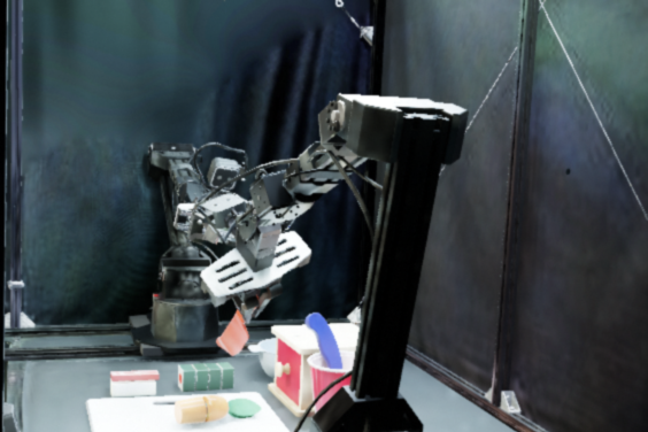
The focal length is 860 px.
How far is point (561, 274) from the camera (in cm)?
124.6
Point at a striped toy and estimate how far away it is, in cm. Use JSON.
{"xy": [115, 377], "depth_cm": 139.5}
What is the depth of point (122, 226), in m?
1.806
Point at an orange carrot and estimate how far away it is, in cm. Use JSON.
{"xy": [217, 409], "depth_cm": 126.5}
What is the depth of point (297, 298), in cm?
191.1
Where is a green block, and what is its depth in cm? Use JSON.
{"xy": [203, 372], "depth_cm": 143.9}
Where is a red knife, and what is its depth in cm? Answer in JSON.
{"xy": [233, 340], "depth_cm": 126.5}
